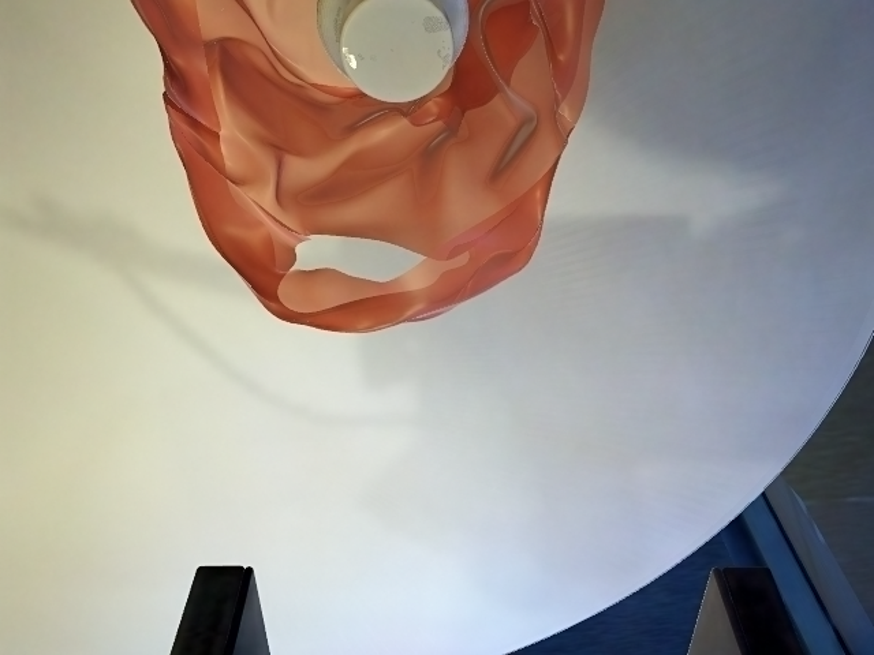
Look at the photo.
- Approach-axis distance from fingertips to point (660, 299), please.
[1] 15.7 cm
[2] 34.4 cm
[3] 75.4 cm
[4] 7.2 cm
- 2
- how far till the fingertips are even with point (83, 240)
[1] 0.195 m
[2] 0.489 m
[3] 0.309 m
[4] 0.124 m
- 3
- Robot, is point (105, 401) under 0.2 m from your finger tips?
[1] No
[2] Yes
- 1
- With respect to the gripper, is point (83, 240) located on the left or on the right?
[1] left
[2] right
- 1
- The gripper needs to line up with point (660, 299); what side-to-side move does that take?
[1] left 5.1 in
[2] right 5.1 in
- 2
